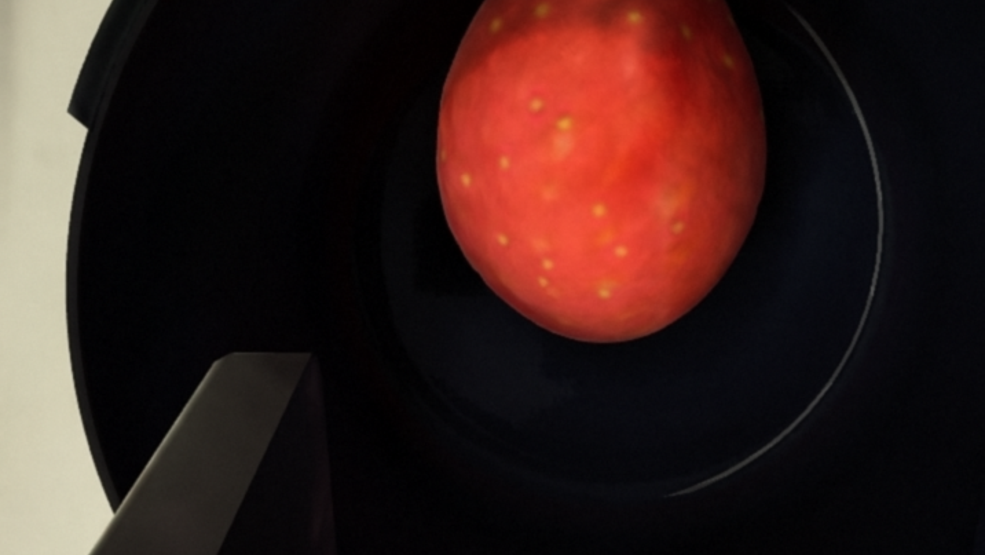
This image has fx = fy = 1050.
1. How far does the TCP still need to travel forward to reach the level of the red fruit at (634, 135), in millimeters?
Looks like 65 millimeters.
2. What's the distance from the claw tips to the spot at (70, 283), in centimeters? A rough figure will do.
7 centimeters.
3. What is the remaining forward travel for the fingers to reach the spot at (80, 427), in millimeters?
About 124 millimeters along the axis.
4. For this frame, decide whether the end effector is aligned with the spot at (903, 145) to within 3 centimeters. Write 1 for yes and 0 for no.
0
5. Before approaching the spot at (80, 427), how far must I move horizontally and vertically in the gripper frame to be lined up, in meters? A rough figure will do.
Move the gripper 0.10 meters to the left and 0.06 meters down.
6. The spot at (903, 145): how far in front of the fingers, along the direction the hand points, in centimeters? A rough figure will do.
That'd be 11 centimeters.
